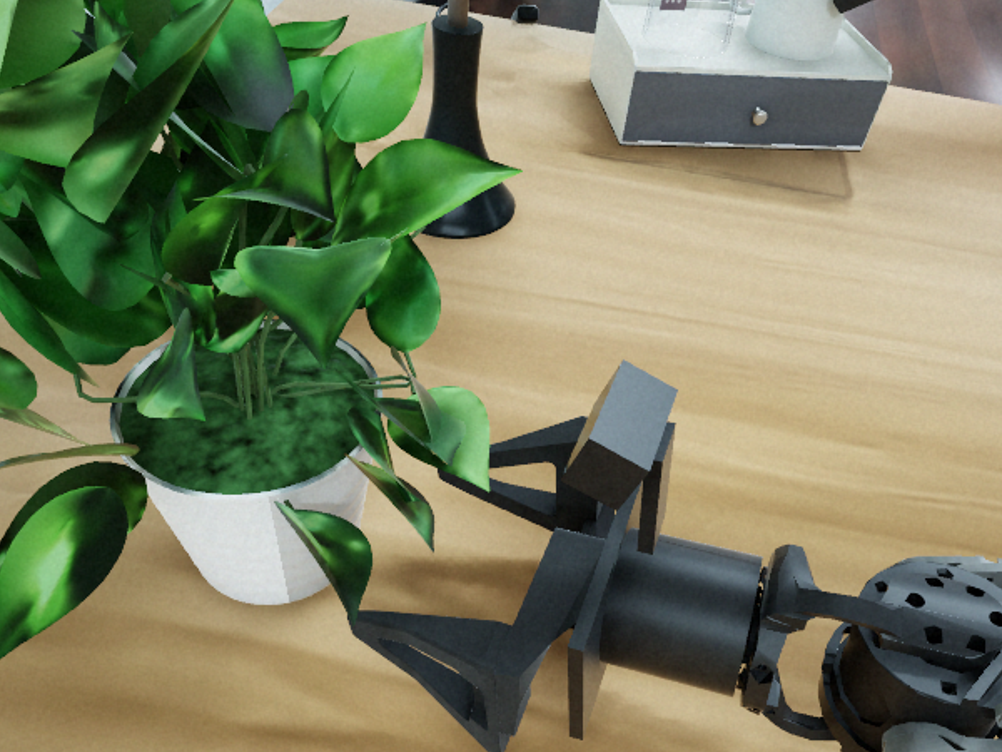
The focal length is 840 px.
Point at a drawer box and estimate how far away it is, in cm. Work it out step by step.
Position in the image: (755, 104)
Endpoints: (591, 66), (883, 98)
Apparent size = √((883 - 591)² + (98 - 66)²) = 294 px
Actual size ≈ 26.3 cm
Distance from the camera = focal length × actual size / apparent size = 840 × 26.3 / 294 = 75.1 cm
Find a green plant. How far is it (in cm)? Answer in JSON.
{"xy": [109, 239], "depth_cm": 26.9}
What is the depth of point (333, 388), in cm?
35.5
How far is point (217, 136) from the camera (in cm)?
25.3
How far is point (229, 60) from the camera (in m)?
0.23
